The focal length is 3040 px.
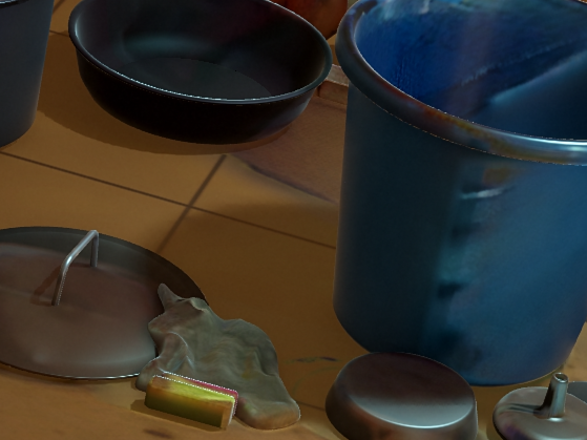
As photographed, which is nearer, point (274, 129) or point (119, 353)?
point (119, 353)

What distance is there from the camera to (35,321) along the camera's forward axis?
2549 millimetres

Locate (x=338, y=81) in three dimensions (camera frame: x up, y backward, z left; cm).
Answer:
(14.0, -306.6, -4.6)

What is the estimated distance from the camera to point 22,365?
250.7 centimetres

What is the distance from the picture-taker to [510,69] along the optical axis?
2.72 metres

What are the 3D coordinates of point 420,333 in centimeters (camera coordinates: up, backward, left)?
(-9.6, -257.8, -10.8)

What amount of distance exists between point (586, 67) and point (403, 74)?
16.3cm

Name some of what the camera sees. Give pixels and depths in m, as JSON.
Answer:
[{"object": "grey cloth", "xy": [248, 370], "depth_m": 2.543}, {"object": "black pan", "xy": [222, 91], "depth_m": 3.013}, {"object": "dark pot lid", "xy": [68, 304], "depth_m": 2.576}, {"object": "wide grey burner cap", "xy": [373, 412], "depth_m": 2.493}, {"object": "blue plastic bucket", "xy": [482, 249], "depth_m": 2.514}]

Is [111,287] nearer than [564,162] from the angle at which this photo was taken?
No

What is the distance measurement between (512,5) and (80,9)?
48.6 cm

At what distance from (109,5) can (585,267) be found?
678 millimetres

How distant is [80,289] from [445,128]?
0.37 m

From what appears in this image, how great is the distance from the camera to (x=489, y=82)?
8.948 feet

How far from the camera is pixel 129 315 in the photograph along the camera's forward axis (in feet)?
8.47

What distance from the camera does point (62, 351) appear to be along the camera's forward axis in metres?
2.52

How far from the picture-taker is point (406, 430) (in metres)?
2.48

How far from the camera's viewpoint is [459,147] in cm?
246.4

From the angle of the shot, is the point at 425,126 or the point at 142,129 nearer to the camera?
the point at 425,126
